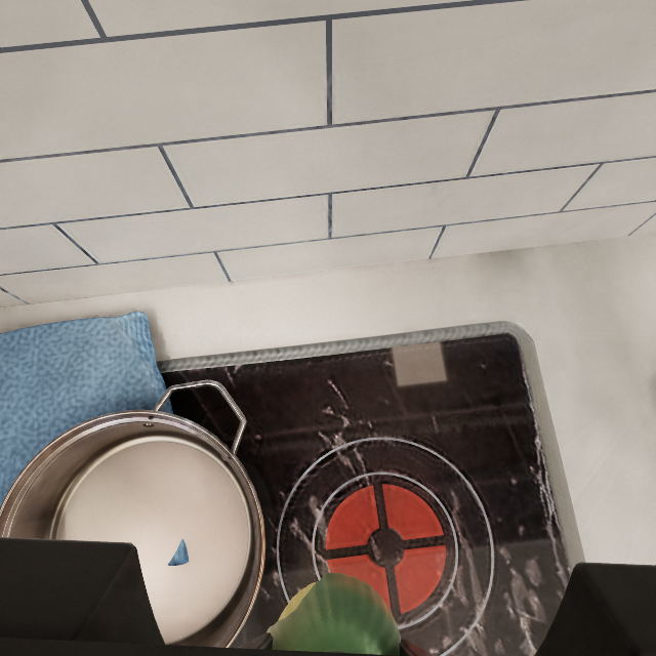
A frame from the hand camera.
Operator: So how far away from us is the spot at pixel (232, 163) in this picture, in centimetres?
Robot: approximately 16.4 cm
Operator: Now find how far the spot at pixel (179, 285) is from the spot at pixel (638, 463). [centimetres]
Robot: approximately 22.6 cm
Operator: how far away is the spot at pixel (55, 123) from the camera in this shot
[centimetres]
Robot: approximately 13.8 cm
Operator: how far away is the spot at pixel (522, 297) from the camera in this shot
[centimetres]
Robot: approximately 25.4 cm
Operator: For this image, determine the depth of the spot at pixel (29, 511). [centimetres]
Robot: approximately 20.3 cm
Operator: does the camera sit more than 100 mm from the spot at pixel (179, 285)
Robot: yes
